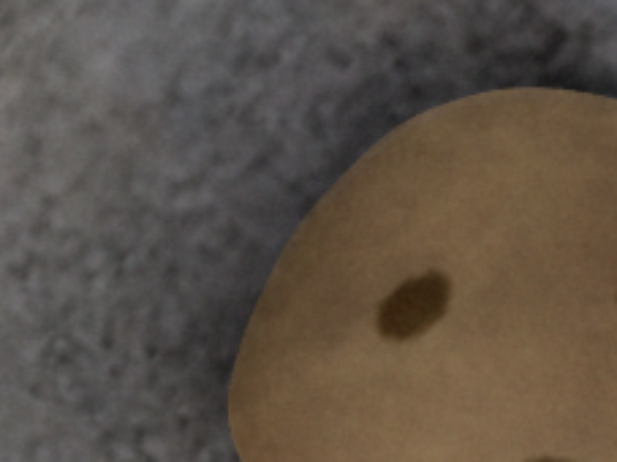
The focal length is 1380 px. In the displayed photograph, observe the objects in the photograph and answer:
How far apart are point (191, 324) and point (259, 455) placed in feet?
0.09

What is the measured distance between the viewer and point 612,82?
0.13 meters

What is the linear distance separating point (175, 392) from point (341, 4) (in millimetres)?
42

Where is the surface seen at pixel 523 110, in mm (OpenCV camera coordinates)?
(17, -10, 110)

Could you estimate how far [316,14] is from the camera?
0.13m

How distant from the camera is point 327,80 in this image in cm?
13.1

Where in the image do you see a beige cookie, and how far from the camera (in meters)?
(525, 322), 0.103 meters

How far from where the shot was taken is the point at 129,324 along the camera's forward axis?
5.38 inches

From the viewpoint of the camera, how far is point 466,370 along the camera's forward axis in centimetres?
10.4

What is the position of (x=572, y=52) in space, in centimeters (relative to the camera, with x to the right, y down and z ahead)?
(2.4, -1.6, 12.7)

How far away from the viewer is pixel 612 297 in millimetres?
103

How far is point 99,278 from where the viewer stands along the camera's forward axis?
13.6cm

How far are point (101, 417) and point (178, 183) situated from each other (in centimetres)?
2.5

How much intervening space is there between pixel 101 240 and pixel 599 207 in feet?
0.17

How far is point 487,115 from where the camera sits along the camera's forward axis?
11.1 cm
